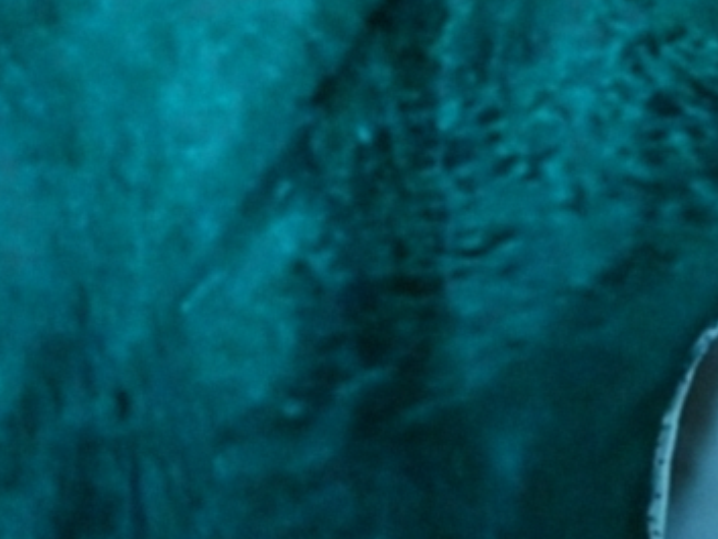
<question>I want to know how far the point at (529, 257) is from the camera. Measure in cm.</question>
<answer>5.9 cm</answer>
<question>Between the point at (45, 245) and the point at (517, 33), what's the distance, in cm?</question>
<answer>2.3 cm</answer>
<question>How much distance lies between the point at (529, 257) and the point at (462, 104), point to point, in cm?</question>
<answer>0.8 cm</answer>
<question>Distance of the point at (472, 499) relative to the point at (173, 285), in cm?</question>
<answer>1.6 cm</answer>
